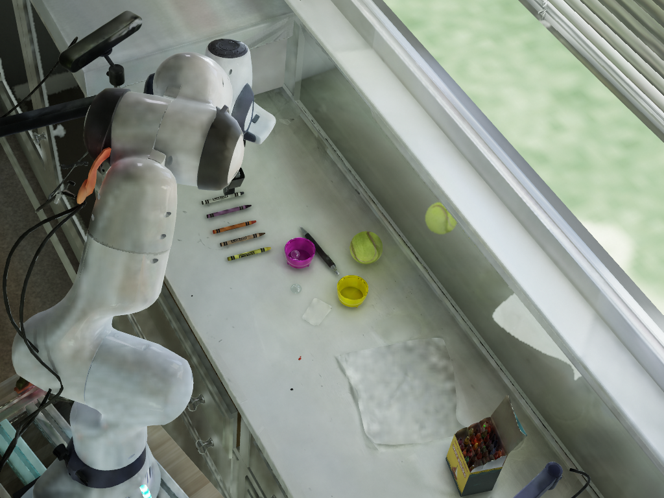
The white napkin near (403,404) is at a depth of 1.87 metres.
The yellow round container near (351,292) is at a depth of 2.02 metres.
The magenta container near (302,248) is at a depth of 2.07 metres.
The surface at (102,226) is at a depth of 1.37 metres.
The crayon box near (502,436) is at a depth of 1.71 metres.
The yellow green tennis ball near (368,246) is at a depth of 2.03 metres.
Relative to the camera, the surface at (268,71) sits at a depth of 2.31 metres.
The surface at (192,423) sits 2.32 metres from the camera.
